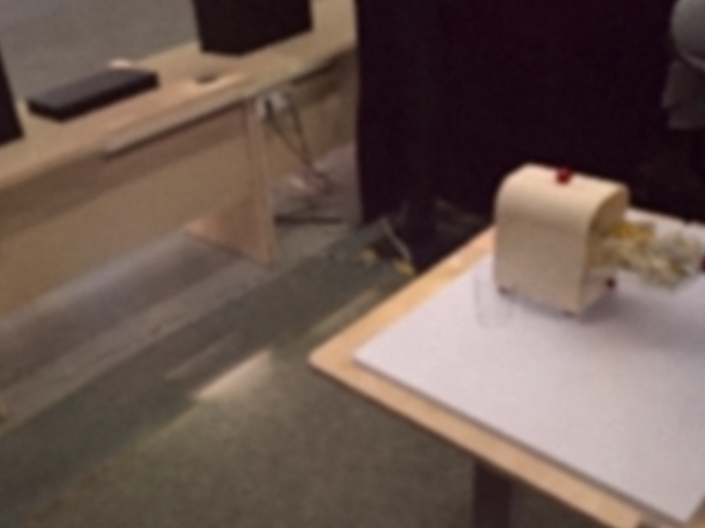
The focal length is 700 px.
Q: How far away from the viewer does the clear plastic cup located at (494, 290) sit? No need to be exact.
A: ~4 ft
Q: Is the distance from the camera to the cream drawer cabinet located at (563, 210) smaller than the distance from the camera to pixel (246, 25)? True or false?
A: true
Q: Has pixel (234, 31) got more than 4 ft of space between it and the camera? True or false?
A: true
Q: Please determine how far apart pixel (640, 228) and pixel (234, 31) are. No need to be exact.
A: ~6 ft
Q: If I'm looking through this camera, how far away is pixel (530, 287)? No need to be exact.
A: ~4 ft
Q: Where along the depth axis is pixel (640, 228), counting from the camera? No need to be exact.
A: ~4 ft
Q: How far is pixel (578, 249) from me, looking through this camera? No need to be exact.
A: ~4 ft
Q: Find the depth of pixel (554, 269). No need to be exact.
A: ~4 ft
